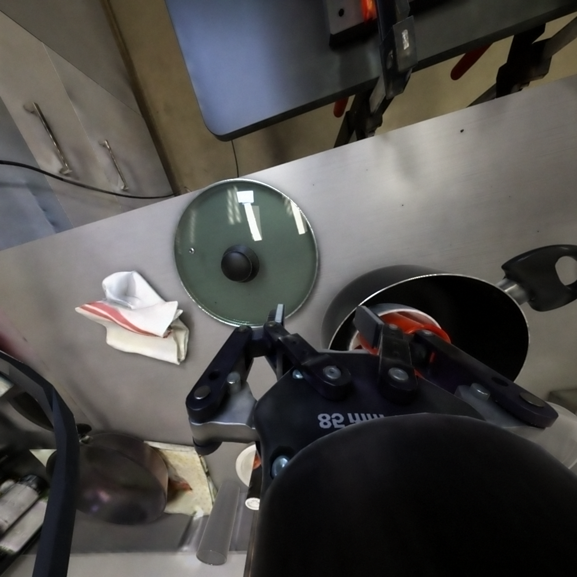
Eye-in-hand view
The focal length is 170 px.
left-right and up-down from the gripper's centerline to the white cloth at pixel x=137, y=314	Left by 27.9 cm and down by 5.6 cm
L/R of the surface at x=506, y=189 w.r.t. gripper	Right
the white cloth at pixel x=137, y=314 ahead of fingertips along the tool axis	10.0 cm
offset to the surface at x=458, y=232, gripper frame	Right by 23.5 cm, up by 7.3 cm and forward by 12.7 cm
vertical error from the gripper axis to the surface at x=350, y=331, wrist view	Down by 6.9 cm
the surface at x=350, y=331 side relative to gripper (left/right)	Right
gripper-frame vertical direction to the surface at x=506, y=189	Up
